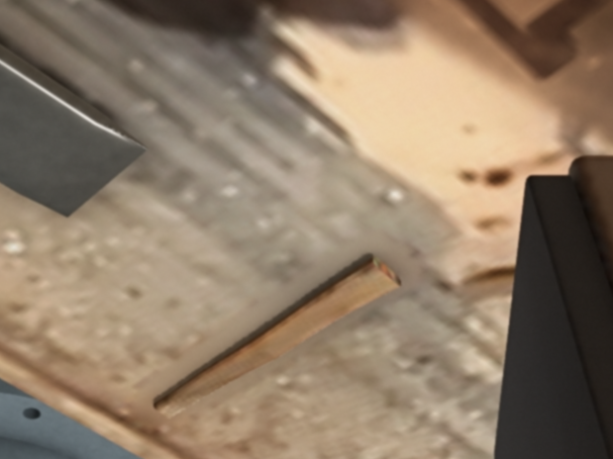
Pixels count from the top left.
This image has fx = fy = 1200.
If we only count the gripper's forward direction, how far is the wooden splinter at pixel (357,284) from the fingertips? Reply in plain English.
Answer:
Approx. 3.5 inches.
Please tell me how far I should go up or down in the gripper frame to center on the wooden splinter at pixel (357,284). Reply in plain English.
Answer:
The gripper should go 2.8 inches down.
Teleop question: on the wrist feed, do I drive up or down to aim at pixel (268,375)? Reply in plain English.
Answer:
Shift down.
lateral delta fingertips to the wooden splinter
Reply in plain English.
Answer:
I'd say 0.6 inches to the right.
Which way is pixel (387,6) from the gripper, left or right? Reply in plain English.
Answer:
Right, no doubt.
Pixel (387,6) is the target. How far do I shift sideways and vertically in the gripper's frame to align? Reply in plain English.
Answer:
You'd move 0.8 inches to the right and 0.6 inches down.
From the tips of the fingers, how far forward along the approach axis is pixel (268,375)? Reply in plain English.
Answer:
3.7 inches forward.
